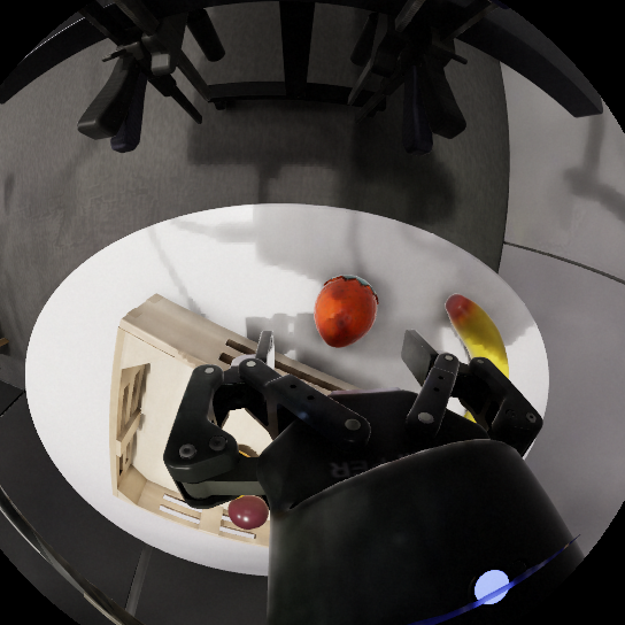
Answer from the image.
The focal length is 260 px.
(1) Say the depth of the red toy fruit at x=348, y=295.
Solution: 158 millimetres.
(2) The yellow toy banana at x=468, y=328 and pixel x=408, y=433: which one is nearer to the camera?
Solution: Pixel x=408, y=433.
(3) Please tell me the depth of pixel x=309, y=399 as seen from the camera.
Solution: 85 millimetres.
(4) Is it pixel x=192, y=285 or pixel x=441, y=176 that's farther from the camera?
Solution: Pixel x=441, y=176.
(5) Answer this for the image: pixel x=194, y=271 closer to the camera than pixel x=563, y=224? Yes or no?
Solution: Yes.
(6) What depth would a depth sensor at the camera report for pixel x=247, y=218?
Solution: 167 millimetres.
